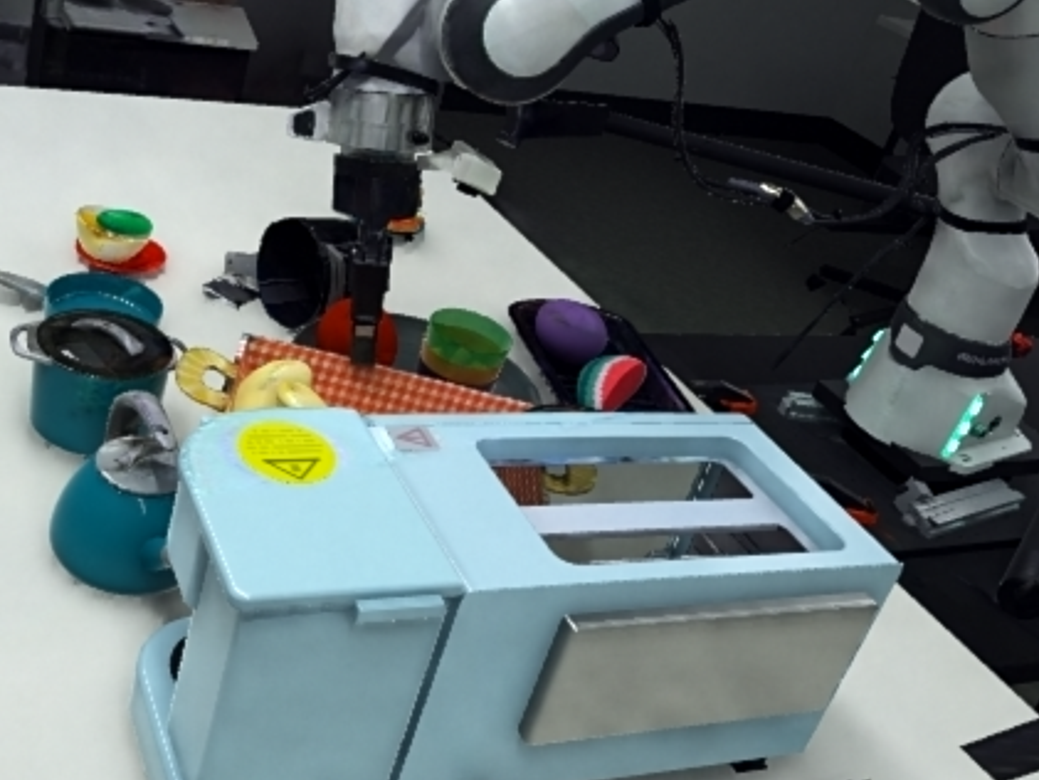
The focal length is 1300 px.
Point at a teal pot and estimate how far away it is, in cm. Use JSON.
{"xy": [72, 408], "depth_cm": 104.5}
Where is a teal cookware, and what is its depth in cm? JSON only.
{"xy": [104, 534], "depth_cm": 92.2}
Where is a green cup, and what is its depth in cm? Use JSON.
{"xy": [477, 336], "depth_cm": 121.0}
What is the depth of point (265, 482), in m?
0.741
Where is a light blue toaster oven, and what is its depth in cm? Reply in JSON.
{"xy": [398, 603], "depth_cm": 68.6}
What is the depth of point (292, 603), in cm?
66.5
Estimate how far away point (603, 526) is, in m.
0.828
